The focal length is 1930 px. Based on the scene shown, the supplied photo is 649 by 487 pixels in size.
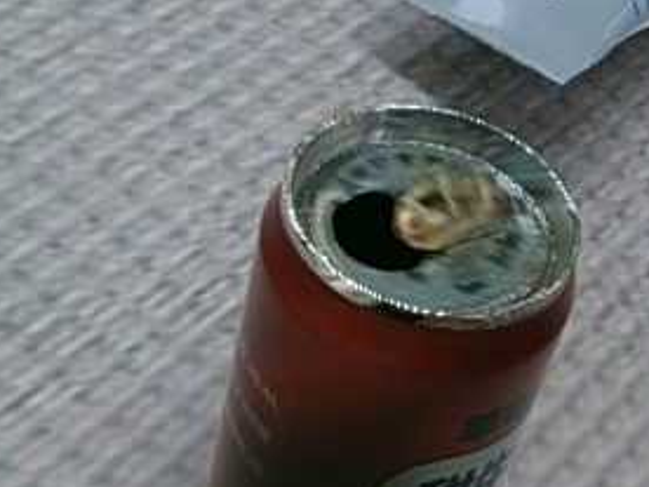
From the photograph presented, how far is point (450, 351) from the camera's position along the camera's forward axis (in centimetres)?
29.3

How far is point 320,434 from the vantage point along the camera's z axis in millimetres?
309

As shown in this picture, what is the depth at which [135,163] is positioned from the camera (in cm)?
42.9

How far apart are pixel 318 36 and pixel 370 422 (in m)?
0.185

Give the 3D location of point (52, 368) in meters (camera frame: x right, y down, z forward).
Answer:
(-0.053, 0.025, 0.384)

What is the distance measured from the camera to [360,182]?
1.027 ft

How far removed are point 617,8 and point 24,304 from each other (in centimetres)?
15.4

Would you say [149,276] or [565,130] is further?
[565,130]

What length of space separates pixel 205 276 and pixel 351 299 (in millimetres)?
120

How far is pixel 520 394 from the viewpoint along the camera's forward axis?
0.308 m

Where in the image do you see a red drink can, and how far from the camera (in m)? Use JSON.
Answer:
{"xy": [372, 332], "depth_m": 0.293}

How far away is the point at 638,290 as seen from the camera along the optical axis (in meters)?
0.428

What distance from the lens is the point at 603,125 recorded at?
0.467 m

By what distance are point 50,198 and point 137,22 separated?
0.210ft

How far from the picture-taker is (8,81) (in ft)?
1.444

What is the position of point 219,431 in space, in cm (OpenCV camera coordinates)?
(-1.8, 3.3, 34.2)
